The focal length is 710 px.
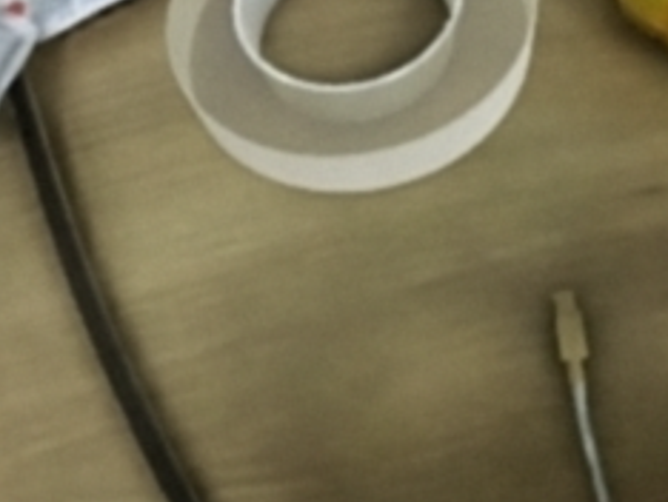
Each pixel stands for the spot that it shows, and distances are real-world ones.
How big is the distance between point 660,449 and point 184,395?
16.6 centimetres

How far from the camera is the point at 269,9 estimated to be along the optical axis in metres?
0.27

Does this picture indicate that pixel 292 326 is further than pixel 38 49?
No

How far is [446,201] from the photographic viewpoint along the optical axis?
24.5 cm

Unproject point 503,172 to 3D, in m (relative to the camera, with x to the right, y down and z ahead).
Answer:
(0.059, -0.028, 0.245)

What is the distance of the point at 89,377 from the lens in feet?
0.82

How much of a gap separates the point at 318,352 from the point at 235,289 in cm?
3.7

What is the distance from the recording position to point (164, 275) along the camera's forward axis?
0.25 metres

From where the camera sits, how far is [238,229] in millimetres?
254

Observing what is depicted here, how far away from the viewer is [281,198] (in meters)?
0.26

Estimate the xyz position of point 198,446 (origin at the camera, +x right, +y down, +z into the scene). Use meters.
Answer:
(-0.048, 0.066, 0.237)

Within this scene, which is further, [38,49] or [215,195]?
[38,49]

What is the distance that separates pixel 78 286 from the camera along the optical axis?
244 millimetres

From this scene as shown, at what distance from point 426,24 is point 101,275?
0.506 ft

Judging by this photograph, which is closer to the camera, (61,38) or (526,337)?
(526,337)

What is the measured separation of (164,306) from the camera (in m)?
0.25

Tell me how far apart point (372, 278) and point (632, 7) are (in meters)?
0.14
